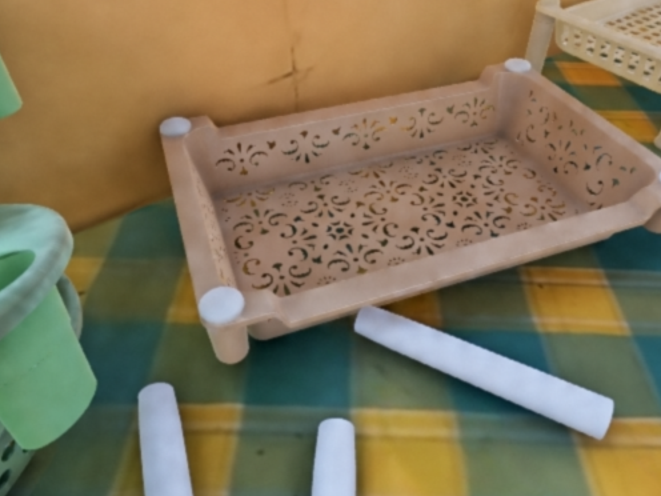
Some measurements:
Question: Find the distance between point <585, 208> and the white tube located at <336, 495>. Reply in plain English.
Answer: Roughly 9.8 inches.

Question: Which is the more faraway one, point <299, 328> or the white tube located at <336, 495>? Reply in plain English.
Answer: I think point <299, 328>.

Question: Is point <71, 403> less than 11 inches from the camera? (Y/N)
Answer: Y

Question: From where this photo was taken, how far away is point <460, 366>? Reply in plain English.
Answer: It's about 9.6 inches away.

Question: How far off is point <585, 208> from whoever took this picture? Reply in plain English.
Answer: Approximately 13.4 inches.

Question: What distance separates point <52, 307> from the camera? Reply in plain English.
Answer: Looks like 5.4 inches.

